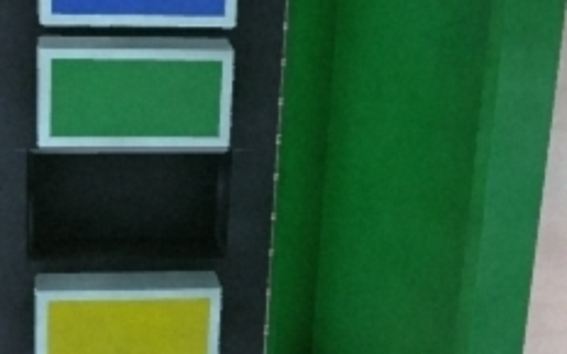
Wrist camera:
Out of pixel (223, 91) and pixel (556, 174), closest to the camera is pixel (223, 91).
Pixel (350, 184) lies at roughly 20.7 cm from the camera.
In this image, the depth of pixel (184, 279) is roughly 20.9 cm.
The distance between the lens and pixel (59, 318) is 20.4 cm.
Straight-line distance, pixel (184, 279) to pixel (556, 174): 6.2 cm.
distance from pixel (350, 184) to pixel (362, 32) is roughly 2.2 cm
